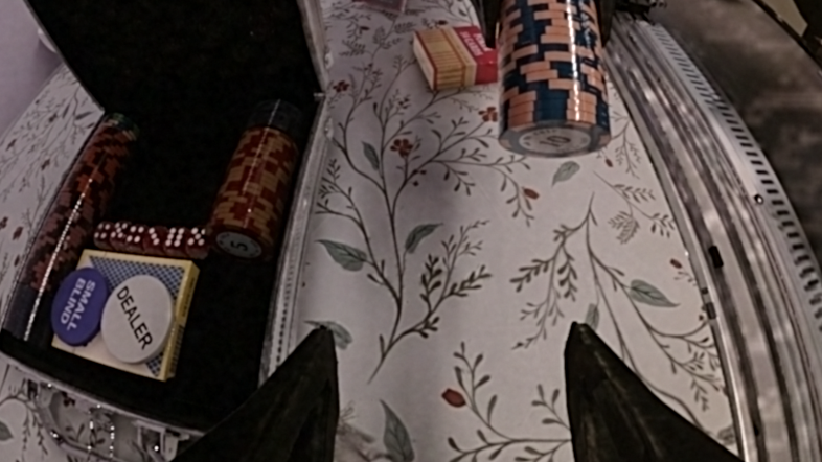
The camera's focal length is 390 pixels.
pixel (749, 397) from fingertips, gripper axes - 17.8 cm right / 10.9 cm down / 1.2 cm forward
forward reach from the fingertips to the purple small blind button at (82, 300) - 2.7 cm
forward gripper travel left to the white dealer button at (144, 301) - 3.6 cm
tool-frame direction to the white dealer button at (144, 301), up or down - down
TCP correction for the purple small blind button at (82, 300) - 20.0 cm left / 3.8 cm down
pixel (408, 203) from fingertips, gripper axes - 2.6 cm left / 4.6 cm down / 13.5 cm forward
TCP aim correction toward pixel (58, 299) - 22.2 cm left / 3.8 cm down
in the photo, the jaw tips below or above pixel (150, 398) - above
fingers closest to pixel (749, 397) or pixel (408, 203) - pixel (408, 203)
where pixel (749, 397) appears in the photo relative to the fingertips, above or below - below
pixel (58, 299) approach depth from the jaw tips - 2.2 cm
